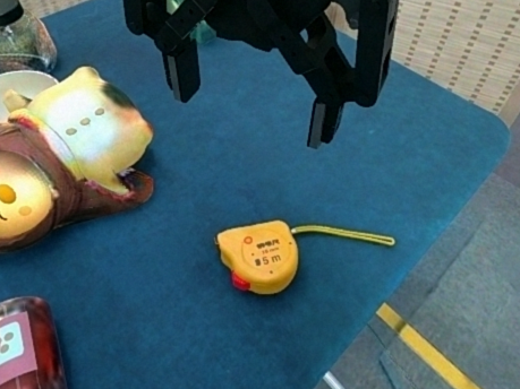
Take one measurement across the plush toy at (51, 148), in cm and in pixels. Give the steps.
Physical size ~ 14.0 cm
Endpoints: (35, 97), (75, 223)
Size in pixels = sqrt((75 - 35)**2 + (223 - 97)**2) = 132 px
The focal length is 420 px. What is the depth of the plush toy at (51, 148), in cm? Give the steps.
Distance from the camera = focal length * physical size / size in pixels = 420 * 14.0 / 132 = 44.5 cm
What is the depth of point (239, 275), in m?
0.410
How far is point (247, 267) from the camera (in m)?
0.410
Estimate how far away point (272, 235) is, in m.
0.432
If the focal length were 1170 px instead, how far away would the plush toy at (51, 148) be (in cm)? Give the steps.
Distance from the camera = focal length * physical size / size in pixels = 1170 * 14.0 / 132 = 124.1 cm
